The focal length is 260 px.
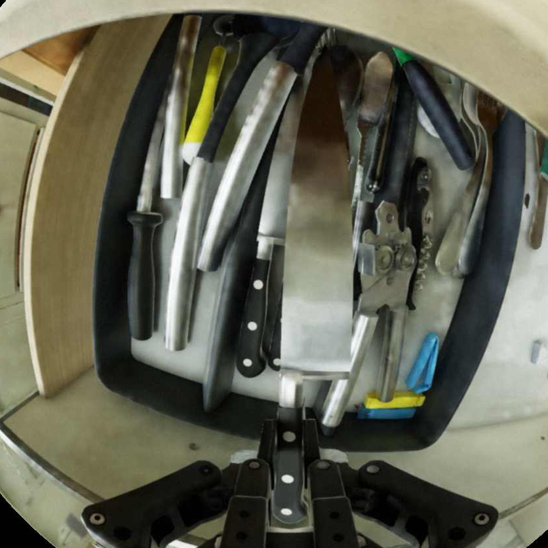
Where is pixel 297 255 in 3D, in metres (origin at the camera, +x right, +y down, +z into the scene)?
(0.012, -0.010, 0.136)

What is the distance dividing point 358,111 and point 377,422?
0.946 ft

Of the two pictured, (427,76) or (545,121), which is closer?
(545,121)

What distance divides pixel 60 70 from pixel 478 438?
0.580m

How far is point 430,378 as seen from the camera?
0.210 m

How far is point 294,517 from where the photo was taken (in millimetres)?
120

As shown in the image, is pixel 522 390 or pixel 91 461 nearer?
pixel 91 461

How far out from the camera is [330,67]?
0.454 feet

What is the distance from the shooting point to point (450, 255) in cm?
18.9

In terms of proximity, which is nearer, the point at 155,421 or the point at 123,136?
the point at 123,136

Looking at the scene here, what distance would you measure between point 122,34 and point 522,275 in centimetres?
46.6

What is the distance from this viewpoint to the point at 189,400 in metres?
0.212

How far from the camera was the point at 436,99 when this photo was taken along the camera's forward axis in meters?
0.146

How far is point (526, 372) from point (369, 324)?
31.5 centimetres

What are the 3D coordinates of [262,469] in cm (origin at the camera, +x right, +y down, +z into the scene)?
(-0.6, 7.7, 8.3)

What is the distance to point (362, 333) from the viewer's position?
167 millimetres

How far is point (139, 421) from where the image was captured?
19.1cm
